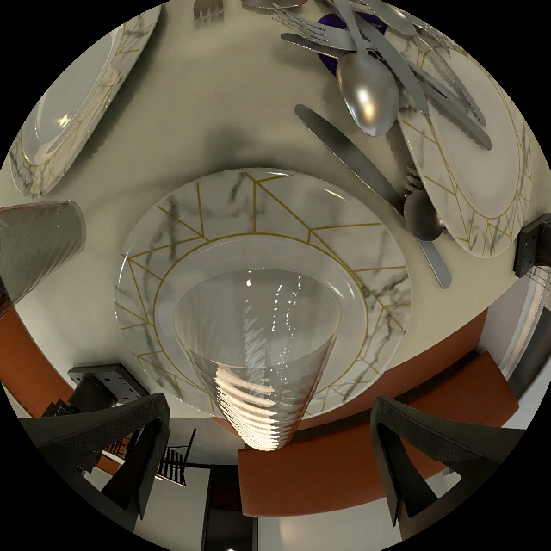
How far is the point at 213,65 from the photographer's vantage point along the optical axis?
0.270ft

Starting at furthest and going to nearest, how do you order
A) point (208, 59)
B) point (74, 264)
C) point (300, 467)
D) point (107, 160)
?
point (300, 467), point (74, 264), point (107, 160), point (208, 59)

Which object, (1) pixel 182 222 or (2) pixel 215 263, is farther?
(2) pixel 215 263

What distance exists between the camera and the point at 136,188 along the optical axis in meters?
0.12

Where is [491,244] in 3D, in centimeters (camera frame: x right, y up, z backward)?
(21.1, 3.1, -11.6)

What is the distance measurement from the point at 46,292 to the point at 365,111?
1.264ft

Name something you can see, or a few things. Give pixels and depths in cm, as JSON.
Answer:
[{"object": "silver spoon", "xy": [361, 83], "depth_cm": 6.4}, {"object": "clear ribbed glass", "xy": [219, 326], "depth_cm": 13.3}, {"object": "silver knife", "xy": [317, 123], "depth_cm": 10.3}]

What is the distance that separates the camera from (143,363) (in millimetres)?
155

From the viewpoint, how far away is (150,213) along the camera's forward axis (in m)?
0.10

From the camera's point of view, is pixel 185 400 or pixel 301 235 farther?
pixel 185 400

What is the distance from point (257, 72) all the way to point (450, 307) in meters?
0.28

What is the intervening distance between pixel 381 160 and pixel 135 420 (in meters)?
0.20

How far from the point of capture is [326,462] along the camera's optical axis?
605 millimetres

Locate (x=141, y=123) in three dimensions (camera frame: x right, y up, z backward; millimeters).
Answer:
(-98, 111, -96)

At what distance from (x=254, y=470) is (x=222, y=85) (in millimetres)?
1228

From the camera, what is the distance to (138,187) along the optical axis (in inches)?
4.55

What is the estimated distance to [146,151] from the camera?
0.347 feet

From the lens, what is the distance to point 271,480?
23.62 inches
